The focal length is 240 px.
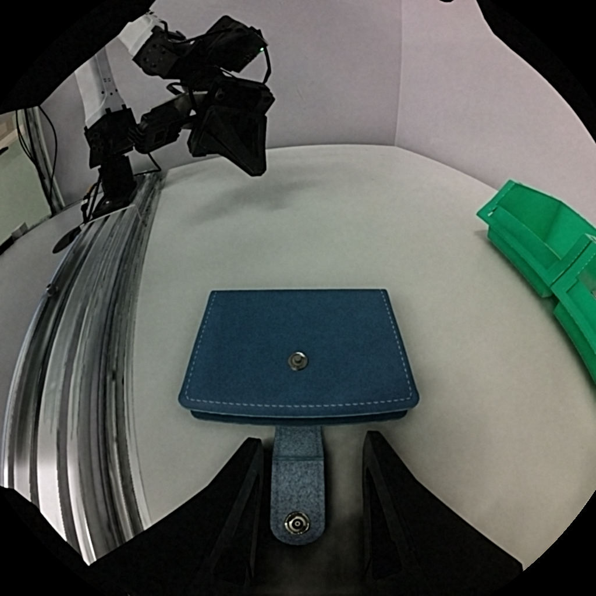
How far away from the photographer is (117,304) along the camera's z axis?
16.9 cm

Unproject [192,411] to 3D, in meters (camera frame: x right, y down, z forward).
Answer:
(-0.051, 0.055, 0.101)

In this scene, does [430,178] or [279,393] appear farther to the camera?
[430,178]

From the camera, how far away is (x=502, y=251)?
0.20m

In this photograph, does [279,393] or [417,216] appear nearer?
[279,393]

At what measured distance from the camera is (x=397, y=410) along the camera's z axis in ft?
0.29

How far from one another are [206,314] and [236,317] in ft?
0.06

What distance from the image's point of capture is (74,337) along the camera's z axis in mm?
124

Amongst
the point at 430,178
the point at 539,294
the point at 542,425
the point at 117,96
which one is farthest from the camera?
the point at 430,178

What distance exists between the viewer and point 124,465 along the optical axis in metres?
0.09

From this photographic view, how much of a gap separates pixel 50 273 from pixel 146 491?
28.8 cm

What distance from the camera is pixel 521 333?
129 mm

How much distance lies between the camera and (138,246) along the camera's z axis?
24.8 centimetres

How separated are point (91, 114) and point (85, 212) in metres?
0.17

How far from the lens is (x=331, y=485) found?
3.16 inches

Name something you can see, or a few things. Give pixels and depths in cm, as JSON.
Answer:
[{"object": "green bin", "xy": [526, 236], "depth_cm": 15.6}, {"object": "blue card holder", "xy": [305, 367], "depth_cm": 10.3}]

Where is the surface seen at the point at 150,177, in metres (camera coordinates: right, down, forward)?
(-0.326, -0.266, 0.426)

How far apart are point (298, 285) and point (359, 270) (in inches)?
1.94
